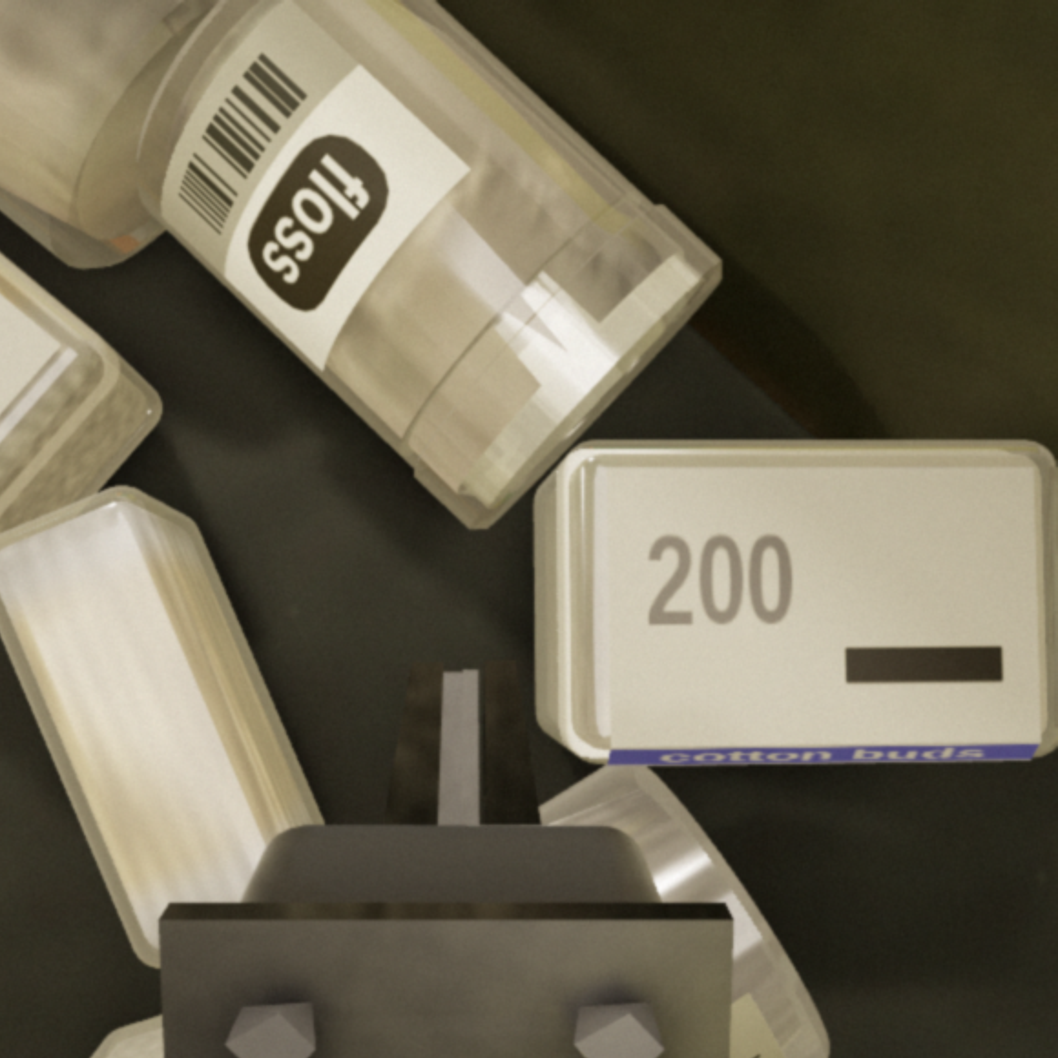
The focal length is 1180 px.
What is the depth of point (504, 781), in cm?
13.4
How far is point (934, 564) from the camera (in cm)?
18.0
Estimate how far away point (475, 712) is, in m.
0.144
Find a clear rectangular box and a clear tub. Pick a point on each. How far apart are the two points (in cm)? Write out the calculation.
Clear rectangular box: at (165, 663), depth ≈ 17.9 cm
Clear tub: at (367, 174), depth ≈ 17.8 cm
Difference across the image ≈ 8.0 cm
Depth difference = 17.9 - 17.8 = 0.1 cm
Distance = √(difference across the image² + depth difference²) = √(8.0² + 0.1²) = 8.0 cm
